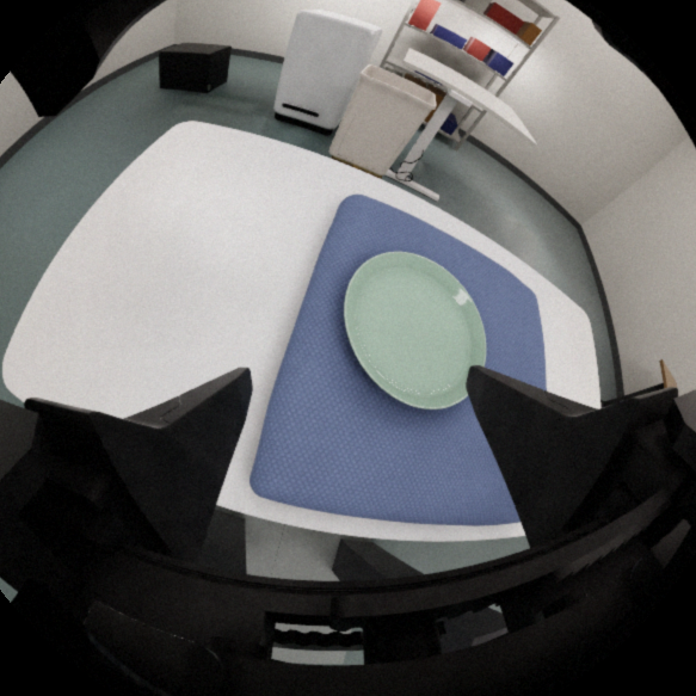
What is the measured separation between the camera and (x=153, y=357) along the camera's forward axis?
0.916 feet

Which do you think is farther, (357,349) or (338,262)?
(338,262)

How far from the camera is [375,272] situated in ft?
1.13

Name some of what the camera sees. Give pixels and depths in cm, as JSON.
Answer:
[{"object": "white bin", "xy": [388, 106], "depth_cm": 92.8}, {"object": "white machine", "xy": [345, 50], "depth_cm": 102.6}, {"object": "green plate", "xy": [406, 328], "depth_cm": 33.9}, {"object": "desk", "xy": [457, 93], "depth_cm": 94.1}]

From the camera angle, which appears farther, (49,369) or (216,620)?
(49,369)

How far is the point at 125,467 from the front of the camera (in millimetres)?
41

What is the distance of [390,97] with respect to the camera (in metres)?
0.88

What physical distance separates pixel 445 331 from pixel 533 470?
0.30 m

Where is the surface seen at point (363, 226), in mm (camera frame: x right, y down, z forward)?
(23, -168, 377)

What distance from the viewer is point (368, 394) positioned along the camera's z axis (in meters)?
0.30

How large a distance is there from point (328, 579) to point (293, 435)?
998mm

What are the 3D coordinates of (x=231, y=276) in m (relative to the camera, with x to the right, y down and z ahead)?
(-0.150, -0.091, 0.342)

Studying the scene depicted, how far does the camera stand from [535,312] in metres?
0.46

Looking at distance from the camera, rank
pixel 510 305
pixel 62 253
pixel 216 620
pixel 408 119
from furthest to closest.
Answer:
1. pixel 408 119
2. pixel 510 305
3. pixel 62 253
4. pixel 216 620

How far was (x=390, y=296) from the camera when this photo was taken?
0.35 metres

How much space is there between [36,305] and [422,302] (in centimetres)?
53.8

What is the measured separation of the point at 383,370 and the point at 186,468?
260 millimetres

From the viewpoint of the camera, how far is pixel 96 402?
0.24 meters
